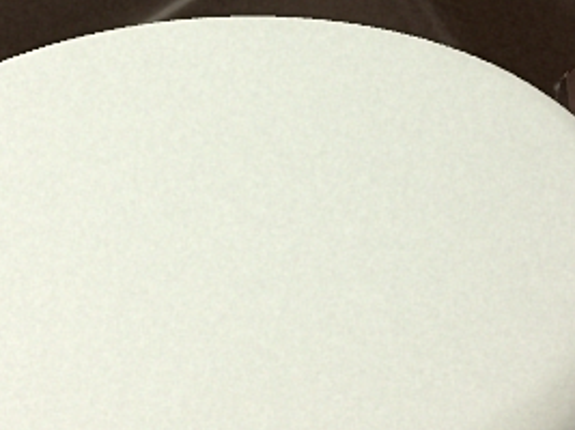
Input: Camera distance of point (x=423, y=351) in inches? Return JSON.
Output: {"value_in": 4.1}
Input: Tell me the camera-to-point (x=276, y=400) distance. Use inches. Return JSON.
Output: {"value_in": 4.0}
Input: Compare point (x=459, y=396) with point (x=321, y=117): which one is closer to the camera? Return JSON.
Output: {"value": "point (x=459, y=396)"}
